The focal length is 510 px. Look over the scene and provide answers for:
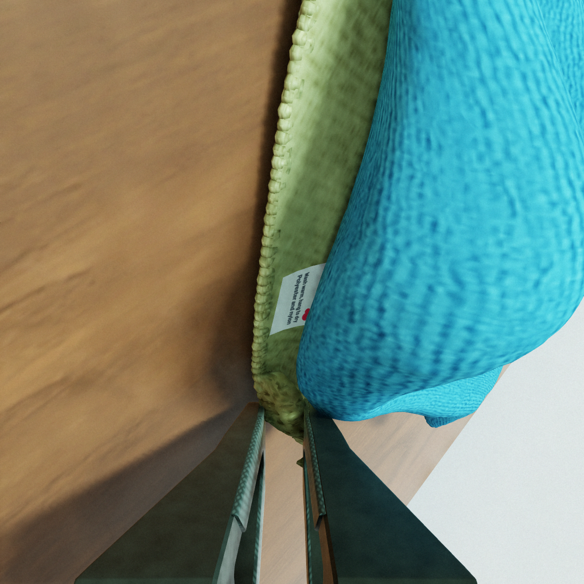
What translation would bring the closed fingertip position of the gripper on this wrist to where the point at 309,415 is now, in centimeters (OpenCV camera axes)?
(0.7, -0.8, -1.8)

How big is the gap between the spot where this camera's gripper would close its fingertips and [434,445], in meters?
0.26

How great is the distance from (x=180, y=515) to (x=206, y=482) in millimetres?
12

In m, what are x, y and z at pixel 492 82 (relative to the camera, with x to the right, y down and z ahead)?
(0.033, -0.035, 0.085)

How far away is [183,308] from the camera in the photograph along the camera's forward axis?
117mm

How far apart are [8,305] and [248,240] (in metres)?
0.06

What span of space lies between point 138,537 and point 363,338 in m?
0.05

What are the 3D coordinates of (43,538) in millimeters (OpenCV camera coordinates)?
(-56, 55, 115)

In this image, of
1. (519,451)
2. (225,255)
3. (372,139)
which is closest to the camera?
(372,139)

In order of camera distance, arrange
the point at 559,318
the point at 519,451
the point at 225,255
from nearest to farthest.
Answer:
the point at 559,318, the point at 225,255, the point at 519,451

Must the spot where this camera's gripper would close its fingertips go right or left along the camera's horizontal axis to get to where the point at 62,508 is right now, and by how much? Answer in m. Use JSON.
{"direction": "left", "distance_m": 0.049}

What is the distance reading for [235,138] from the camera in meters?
0.11

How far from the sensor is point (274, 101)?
0.367 ft

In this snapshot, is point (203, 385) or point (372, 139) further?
point (203, 385)

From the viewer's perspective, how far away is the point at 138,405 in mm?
120

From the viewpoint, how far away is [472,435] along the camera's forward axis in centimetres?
43.4

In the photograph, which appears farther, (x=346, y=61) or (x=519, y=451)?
(x=519, y=451)

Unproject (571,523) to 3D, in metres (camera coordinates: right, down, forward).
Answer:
(0.205, 0.170, 0.377)

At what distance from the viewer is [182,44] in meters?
0.09

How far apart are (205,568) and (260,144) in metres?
0.08

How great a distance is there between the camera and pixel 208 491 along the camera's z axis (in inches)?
3.80

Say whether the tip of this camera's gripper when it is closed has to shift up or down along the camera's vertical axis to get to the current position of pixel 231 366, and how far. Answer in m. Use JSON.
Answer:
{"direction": "up", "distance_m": 0.019}

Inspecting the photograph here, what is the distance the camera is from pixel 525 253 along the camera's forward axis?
77 millimetres

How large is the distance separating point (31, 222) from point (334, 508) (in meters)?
0.07

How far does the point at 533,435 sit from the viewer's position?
1.407ft

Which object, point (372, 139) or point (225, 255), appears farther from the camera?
point (225, 255)

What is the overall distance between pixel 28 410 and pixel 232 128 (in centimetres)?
6.8
